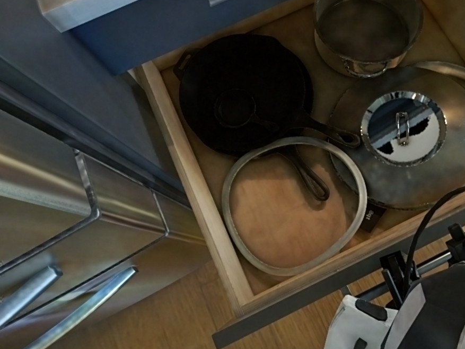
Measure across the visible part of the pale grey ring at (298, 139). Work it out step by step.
True span ≈ 27.0 cm
Opposite edges: (230, 235), (359, 170)
Span in pixels = √((359 - 230)² + (235 - 170)²) = 144 px
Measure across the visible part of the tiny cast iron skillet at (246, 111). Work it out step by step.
True span ≈ 6.8 cm
Opposite edges: (245, 124), (248, 92)
Span in pixels = √((248 - 245)² + (124 - 92)²) = 32 px
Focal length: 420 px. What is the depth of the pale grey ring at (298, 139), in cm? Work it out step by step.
Distance = focal length · true span / span in pixels = 420 · 27.0 / 144 = 78.8 cm
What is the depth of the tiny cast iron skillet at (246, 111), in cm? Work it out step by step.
Distance = focal length · true span / span in pixels = 420 · 6.8 / 32 = 89.2 cm
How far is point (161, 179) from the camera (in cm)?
71.0
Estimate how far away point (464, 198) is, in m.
0.618
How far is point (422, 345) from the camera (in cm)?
26.0
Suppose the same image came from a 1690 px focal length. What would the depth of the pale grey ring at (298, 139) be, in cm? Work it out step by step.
Distance = focal length · true span / span in pixels = 1690 · 27.0 / 144 = 316.9 cm
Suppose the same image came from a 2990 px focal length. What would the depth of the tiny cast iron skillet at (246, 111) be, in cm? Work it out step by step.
Distance = focal length · true span / span in pixels = 2990 · 6.8 / 32 = 635.4 cm
